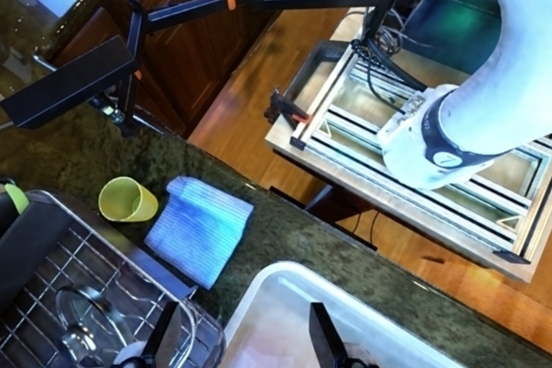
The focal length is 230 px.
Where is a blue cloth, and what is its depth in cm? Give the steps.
Location: (181, 233)
Opposite edges: (177, 268), (215, 188)
Span in pixels = √((215 - 177)² + (268 - 188)²) = 89 px
Actual span ≈ 16.7 cm
Depth = focal length · actual span / span in pixels = 230 · 16.7 / 89 = 43.2 cm
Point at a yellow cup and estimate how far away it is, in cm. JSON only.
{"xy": [120, 198], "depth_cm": 44.3}
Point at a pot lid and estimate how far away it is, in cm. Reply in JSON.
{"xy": [96, 332], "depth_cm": 30.9}
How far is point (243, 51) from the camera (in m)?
1.556
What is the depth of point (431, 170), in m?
0.404
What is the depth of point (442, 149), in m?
0.353
